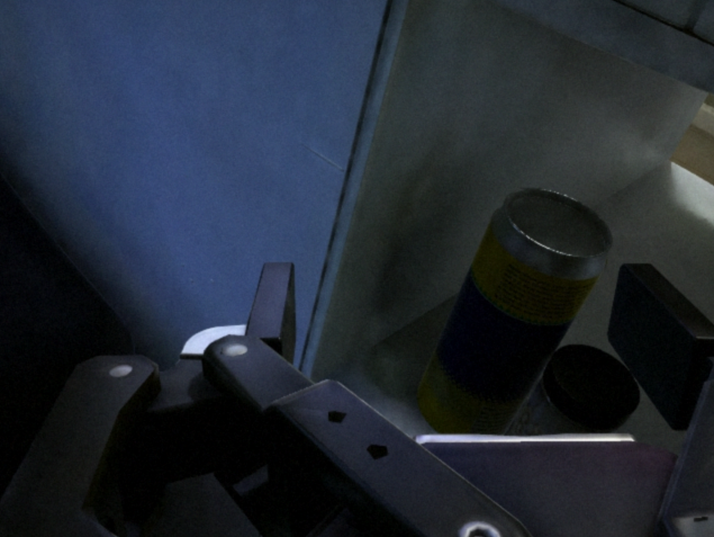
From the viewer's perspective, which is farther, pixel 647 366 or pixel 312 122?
pixel 312 122

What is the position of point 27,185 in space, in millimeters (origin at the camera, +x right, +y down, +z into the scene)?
(-295, -75, 598)

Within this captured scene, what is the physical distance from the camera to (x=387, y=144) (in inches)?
11.66

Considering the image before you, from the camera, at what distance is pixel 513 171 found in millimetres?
425

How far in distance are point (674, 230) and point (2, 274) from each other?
558 mm

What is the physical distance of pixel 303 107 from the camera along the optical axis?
30.9 cm

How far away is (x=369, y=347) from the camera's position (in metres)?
0.42

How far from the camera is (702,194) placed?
692mm

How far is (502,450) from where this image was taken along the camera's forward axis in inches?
3.84

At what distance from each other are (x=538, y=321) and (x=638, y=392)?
0.06 meters

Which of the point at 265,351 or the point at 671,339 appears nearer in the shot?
the point at 265,351

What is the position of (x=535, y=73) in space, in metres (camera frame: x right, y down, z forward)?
(0.097, -0.106, 0.363)

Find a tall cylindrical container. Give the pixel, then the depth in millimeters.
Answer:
(523, 239), 294 millimeters

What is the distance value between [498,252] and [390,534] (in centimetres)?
23.9

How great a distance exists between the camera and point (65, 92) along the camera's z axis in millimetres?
478

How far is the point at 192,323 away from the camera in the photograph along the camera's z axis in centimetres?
46.6

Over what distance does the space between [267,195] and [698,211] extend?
496mm

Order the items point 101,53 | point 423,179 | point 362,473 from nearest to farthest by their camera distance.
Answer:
point 362,473 → point 423,179 → point 101,53
